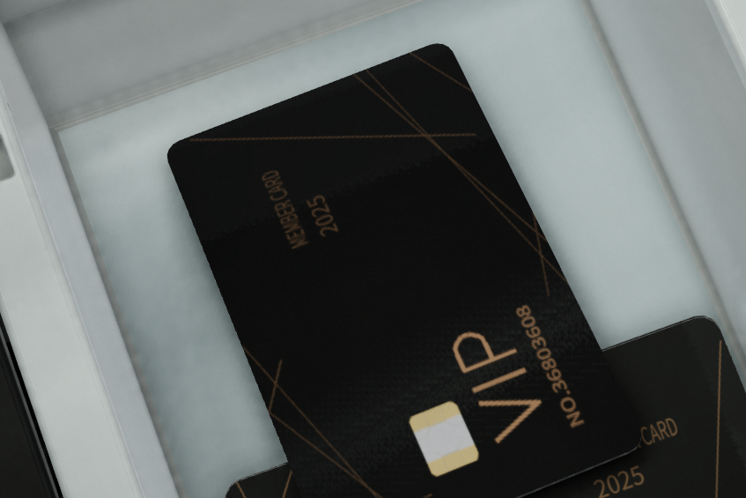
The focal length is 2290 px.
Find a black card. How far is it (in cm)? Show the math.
Location: (420, 247)
Edge pixels: (247, 360), (546, 240)
Size in the image = √((546 − 247)² + (360 − 240)²) = 322 px
True size ≈ 5.4 cm
Distance from the camera = focal length × true size ÷ size in the image = 2290 × 5.4 ÷ 322 = 38.4 cm
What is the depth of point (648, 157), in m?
0.402
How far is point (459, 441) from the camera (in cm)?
36.8
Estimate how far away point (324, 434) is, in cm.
37.0
